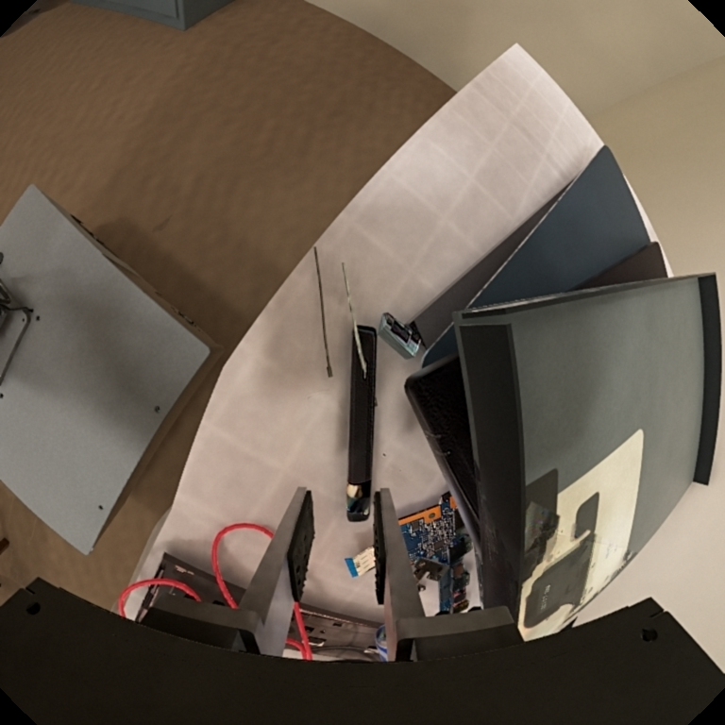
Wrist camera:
Measured from the camera, is pixel x=166, y=405 farther than pixel x=636, y=446? Return a boolean. Answer: True
Does pixel x=561, y=554 appear closer to the camera than pixel x=13, y=296 in this picture? Return a boolean. Answer: True
depth from camera for pixel x=124, y=277
(Unit: inches) Digits only. Answer: 19
If I'm looking through this camera, how far away is pixel x=367, y=644? (Unit: inches) Digits only. Answer: 7
If I'm looking through this camera, how far away is pixel x=633, y=318? (Unit: inches) Digits only. Answer: 6
